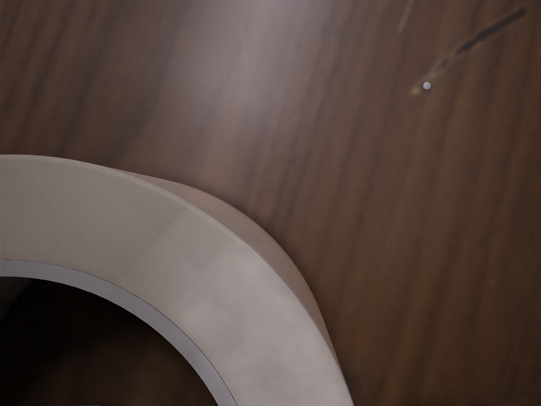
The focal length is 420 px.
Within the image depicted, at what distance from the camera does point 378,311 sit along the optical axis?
114mm

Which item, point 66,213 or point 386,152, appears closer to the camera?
point 66,213

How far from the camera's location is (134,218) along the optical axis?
0.217ft

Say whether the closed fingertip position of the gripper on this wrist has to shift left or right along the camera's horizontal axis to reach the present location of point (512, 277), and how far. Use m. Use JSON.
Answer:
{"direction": "right", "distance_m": 0.062}

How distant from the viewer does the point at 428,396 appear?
0.373ft

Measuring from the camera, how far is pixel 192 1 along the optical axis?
0.381 ft

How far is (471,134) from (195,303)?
0.089 metres

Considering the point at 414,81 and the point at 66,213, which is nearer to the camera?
the point at 66,213

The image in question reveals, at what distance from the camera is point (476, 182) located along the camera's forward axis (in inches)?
4.47

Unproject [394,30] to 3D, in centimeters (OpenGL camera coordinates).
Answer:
(3.4, 4.7, -11.4)

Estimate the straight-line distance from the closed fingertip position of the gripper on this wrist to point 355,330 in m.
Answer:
0.037

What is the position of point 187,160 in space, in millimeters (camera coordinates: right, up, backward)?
(-23, 12, -116)

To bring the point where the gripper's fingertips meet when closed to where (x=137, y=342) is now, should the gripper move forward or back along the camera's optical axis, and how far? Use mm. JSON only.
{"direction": "forward", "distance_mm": 29}

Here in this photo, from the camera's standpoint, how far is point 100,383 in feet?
0.381

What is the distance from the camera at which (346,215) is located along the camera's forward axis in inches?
4.51

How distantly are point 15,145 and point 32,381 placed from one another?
0.217 feet

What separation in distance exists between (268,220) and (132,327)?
0.157 feet

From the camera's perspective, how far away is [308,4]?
0.378 feet

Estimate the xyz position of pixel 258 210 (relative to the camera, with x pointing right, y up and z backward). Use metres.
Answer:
(-0.003, -0.002, -0.115)

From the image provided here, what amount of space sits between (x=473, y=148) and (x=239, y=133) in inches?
2.51

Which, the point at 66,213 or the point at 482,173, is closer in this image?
the point at 66,213

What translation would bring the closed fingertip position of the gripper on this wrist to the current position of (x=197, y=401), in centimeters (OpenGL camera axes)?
(-2.3, -0.6, -2.9)

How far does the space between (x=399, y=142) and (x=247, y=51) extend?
0.160 ft

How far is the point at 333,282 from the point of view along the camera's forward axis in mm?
115

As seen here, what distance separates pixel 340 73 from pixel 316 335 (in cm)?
7.6
